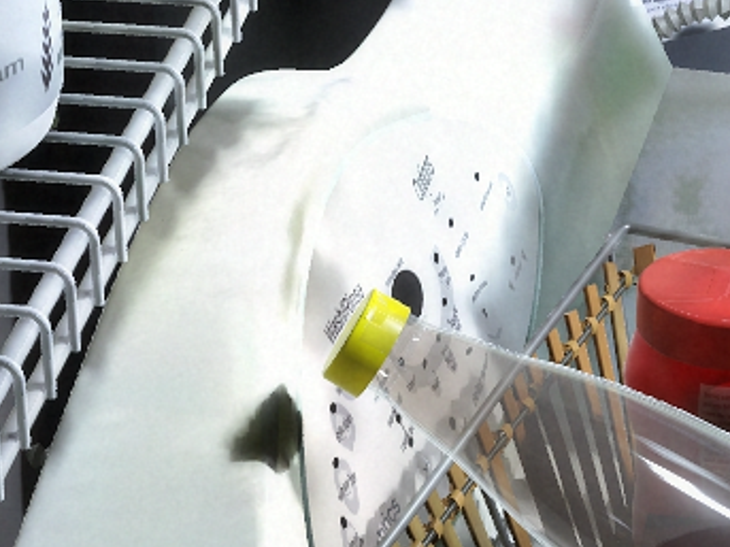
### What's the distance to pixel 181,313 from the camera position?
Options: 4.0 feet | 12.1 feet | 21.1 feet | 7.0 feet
4.0 feet

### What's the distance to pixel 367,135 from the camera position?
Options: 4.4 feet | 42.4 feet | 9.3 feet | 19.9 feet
4.4 feet

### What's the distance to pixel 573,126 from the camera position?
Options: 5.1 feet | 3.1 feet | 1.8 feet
5.1 feet

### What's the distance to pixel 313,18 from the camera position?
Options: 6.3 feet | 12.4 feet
6.3 feet

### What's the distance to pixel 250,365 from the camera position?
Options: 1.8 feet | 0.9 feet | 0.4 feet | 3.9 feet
3.9 feet

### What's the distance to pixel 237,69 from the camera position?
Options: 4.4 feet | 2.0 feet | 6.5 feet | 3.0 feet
6.5 feet

